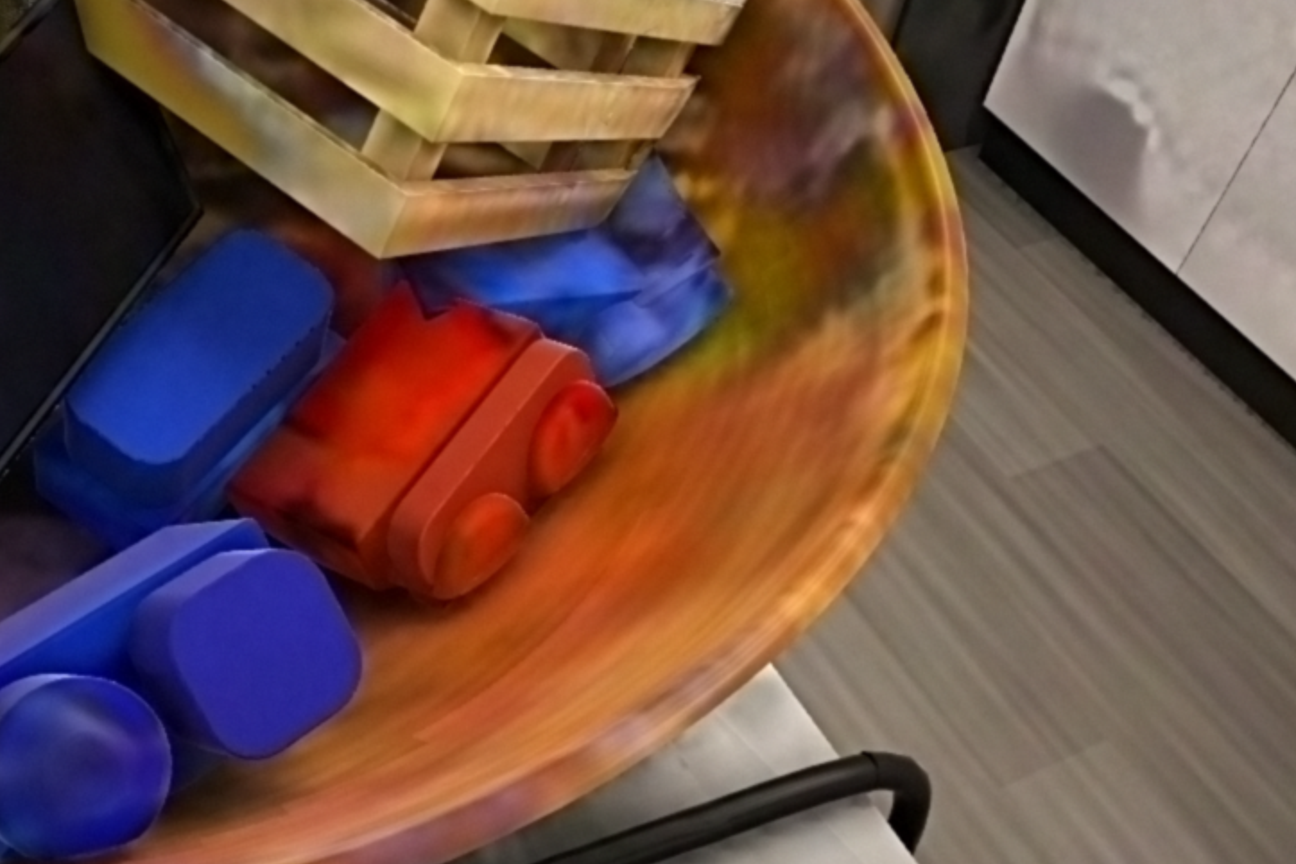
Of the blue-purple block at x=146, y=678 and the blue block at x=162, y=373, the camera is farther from the blue block.
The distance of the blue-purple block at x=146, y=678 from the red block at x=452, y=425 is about 4 in.
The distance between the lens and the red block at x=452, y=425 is 11 in.
